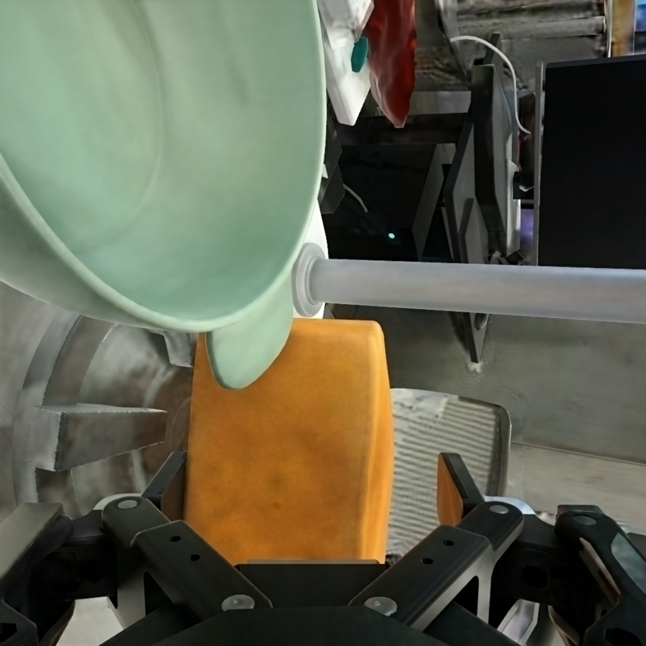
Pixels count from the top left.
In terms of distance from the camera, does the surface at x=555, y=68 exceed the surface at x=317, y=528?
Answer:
Yes.
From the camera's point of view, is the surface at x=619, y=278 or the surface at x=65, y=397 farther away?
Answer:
The surface at x=619, y=278.
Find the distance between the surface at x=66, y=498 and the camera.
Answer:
Around 0.192 meters.
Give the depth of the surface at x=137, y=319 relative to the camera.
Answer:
Around 0.108 meters.
